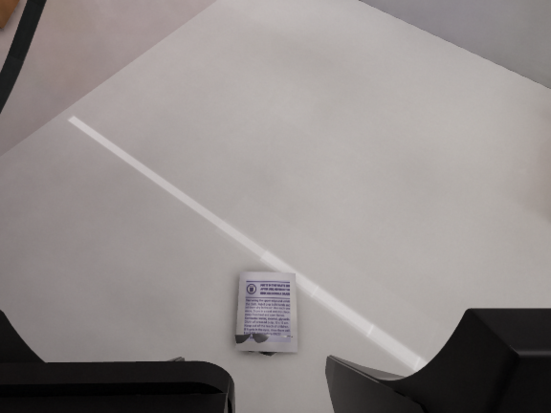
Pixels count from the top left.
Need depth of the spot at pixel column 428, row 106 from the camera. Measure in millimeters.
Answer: Around 306mm.
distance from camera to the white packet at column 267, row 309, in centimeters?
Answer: 20.7cm or so.
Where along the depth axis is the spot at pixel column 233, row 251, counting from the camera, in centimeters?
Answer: Maybe 23.3cm.
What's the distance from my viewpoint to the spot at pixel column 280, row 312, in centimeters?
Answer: 20.9cm.
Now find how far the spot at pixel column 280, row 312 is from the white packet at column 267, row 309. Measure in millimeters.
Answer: Roughly 10mm in a straight line.
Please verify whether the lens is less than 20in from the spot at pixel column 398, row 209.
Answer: yes
